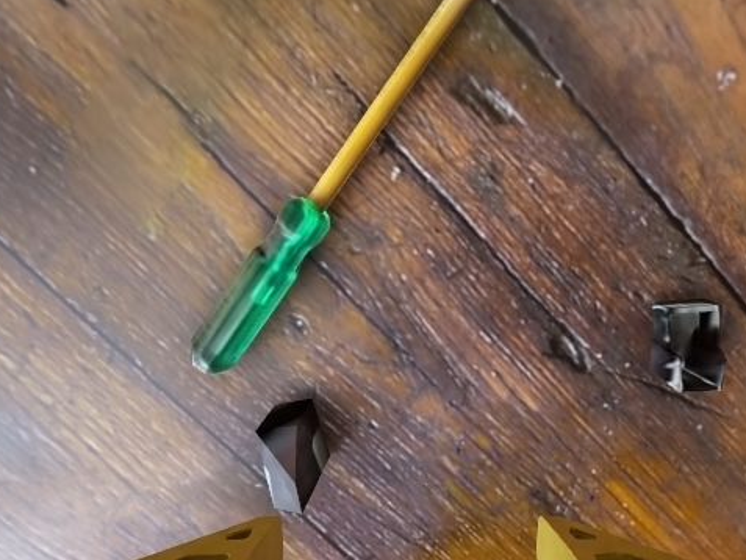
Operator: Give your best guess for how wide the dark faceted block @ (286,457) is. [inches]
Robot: Probably around 1.0 inches.
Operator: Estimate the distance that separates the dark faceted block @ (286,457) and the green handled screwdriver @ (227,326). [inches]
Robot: About 2.0 inches.
